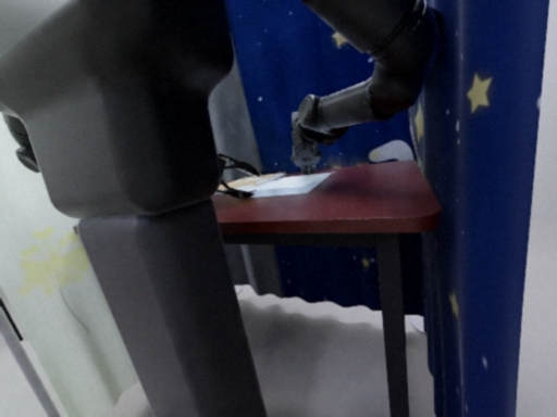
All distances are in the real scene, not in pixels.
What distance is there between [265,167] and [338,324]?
0.817 m

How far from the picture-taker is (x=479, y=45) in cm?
25.8

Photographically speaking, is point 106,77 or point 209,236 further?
point 209,236

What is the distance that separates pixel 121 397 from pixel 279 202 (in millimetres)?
1094

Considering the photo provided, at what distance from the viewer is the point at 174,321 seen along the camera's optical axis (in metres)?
0.334

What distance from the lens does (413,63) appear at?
1.038ft

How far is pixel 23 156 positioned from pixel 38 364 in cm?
131.3

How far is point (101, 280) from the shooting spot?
0.373 m

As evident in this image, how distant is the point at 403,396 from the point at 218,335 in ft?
1.297

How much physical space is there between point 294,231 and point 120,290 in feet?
0.935

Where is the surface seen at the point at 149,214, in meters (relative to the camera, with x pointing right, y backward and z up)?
(-0.161, -0.306, -0.007)

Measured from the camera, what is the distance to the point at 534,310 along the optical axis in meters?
1.052

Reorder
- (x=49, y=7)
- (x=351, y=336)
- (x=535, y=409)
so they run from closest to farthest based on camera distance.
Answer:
(x=49, y=7), (x=535, y=409), (x=351, y=336)

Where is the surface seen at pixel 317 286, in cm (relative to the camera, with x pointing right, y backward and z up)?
(19.0, -121.0, -38.4)

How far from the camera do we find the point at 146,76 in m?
0.260

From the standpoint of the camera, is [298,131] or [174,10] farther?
[298,131]

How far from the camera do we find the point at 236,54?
1009mm

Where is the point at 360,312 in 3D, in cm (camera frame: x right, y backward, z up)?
(41.0, -122.3, -51.8)

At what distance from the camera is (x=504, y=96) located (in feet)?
0.769

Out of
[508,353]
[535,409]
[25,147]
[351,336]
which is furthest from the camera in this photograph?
[351,336]

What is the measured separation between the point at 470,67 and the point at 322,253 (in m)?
0.941

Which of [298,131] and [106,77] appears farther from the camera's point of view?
[298,131]

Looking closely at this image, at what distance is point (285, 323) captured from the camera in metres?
1.243
